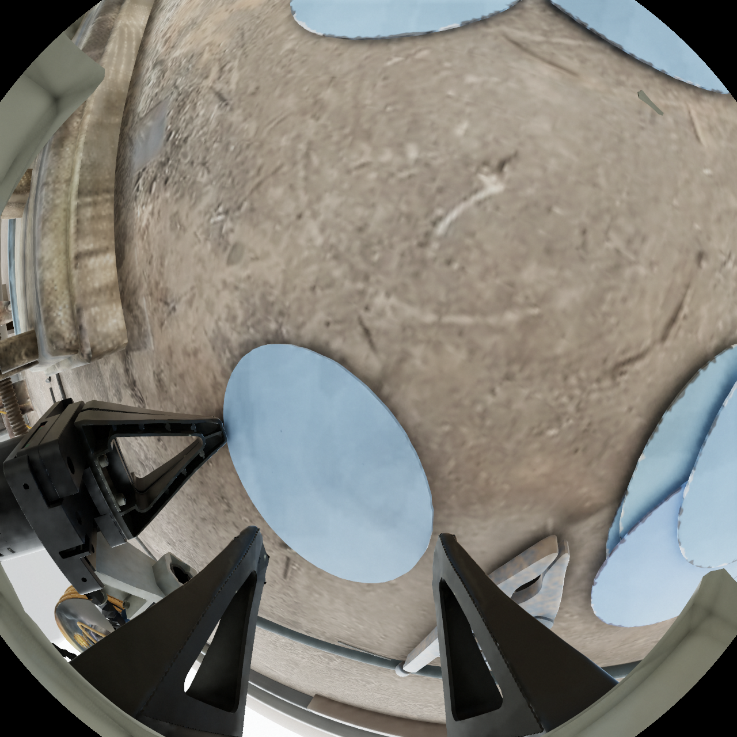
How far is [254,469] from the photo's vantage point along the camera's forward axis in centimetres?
14.7

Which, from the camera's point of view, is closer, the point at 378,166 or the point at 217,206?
the point at 378,166

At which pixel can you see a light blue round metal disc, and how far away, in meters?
(347, 473), 0.108 meters

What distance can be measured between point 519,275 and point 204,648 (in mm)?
896

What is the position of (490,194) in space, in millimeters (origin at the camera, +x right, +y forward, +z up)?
(38, 83, 54)

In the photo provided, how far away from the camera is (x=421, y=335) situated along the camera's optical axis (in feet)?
0.341

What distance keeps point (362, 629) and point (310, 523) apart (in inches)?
5.14

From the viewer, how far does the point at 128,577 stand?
10.4 cm

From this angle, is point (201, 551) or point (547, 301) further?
point (201, 551)

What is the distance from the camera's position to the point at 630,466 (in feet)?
0.279

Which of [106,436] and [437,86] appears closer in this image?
[437,86]

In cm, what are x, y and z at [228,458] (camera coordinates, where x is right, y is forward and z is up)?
(-8.1, 16.4, -5.2)

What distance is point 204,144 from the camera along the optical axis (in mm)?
115

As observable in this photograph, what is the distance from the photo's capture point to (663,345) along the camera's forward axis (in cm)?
7.2

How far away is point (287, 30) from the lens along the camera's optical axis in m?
0.082

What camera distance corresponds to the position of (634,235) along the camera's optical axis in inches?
2.65

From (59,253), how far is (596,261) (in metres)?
0.250

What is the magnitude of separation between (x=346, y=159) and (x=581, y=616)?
0.251 metres
